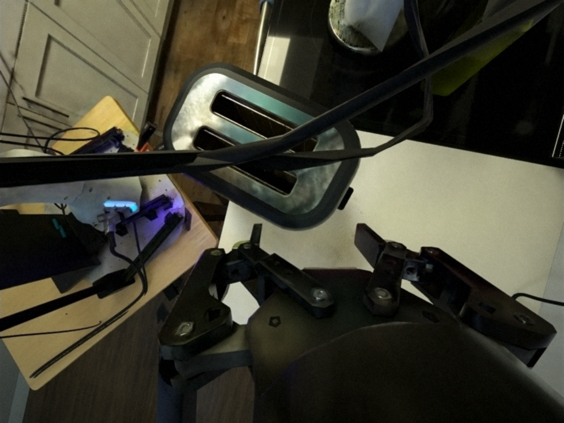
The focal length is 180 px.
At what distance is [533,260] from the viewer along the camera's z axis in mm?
334

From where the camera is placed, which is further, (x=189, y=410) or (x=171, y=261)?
(x=171, y=261)

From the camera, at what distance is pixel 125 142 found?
616 mm

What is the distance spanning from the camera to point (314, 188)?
0.635ft

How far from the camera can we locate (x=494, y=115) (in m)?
0.342

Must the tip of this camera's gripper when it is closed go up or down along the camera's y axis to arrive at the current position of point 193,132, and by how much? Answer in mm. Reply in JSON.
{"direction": "up", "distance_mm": 108}

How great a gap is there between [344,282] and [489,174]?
0.460 meters

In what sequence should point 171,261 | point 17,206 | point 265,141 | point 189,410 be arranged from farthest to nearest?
point 17,206 → point 171,261 → point 189,410 → point 265,141

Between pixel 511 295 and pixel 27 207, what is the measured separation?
143.7 centimetres

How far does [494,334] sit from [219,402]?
1977 mm

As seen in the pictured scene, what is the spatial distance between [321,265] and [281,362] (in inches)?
13.47

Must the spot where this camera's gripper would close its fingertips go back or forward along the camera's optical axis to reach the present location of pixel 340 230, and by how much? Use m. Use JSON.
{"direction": "forward", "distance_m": 0.202}

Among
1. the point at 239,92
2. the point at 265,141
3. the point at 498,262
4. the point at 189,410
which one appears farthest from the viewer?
the point at 498,262

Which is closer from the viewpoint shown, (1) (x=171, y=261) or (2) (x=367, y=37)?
(2) (x=367, y=37)

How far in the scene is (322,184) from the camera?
0.631ft

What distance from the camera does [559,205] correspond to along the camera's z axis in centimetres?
33.0

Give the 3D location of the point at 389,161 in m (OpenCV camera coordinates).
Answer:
(0.219, -0.103, 0.364)

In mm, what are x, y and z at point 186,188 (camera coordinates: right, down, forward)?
(-743, -179, 1397)

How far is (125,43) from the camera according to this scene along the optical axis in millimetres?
1106

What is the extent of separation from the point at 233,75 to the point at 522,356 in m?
0.291

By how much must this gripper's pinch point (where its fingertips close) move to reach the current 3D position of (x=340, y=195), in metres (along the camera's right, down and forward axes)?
(0.039, -0.032, 0.021)

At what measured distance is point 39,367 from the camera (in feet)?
2.139

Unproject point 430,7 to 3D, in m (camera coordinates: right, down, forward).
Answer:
(0.299, -0.408, 0.358)

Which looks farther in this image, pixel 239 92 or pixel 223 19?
pixel 223 19

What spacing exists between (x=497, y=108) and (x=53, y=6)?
5.509 ft

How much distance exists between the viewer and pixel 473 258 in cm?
34.5

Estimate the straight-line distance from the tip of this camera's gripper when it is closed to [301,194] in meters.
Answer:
0.040
